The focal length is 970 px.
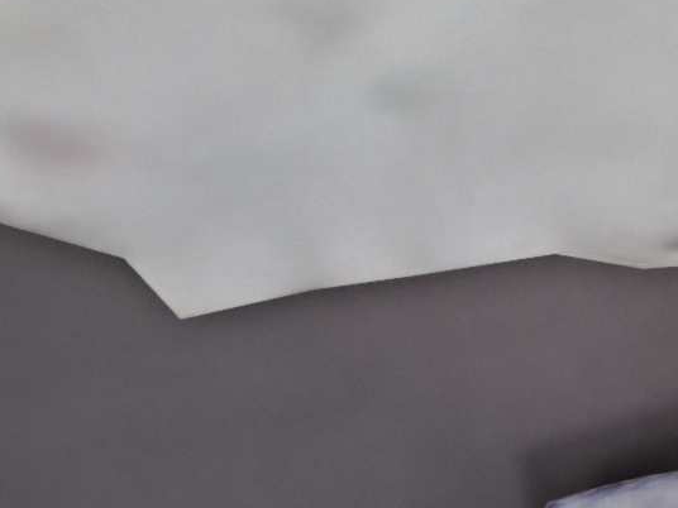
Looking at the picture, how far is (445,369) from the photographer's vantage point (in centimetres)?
19.5

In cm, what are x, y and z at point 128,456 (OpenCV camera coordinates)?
(-4.3, 4.1, 19.8)

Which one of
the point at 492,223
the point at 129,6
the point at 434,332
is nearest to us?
the point at 129,6

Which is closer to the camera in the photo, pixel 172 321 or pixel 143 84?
pixel 143 84

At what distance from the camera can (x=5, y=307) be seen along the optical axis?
6.97 inches

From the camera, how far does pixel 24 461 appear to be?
196 mm

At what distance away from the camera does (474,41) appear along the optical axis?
0.148 metres

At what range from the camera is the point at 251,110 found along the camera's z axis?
0.152 m

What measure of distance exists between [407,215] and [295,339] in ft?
0.127

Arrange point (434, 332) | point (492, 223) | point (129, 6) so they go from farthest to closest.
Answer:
point (434, 332) → point (492, 223) → point (129, 6)

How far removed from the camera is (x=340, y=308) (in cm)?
18.5

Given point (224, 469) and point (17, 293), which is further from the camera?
point (224, 469)

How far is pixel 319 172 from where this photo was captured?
158 millimetres

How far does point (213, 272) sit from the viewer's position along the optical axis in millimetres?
168

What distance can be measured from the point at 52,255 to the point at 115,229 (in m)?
0.018

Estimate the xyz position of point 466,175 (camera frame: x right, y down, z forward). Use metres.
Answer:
(0.021, -0.013, 0.159)

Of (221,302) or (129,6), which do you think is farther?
(221,302)

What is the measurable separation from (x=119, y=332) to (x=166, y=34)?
6.2 centimetres

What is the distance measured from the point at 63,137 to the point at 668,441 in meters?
0.142

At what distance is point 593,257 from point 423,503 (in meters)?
0.072

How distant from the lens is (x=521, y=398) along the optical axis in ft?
0.658

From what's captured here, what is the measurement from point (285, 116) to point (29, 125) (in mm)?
40

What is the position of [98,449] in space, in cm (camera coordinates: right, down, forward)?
(-4.8, 3.9, 19.6)
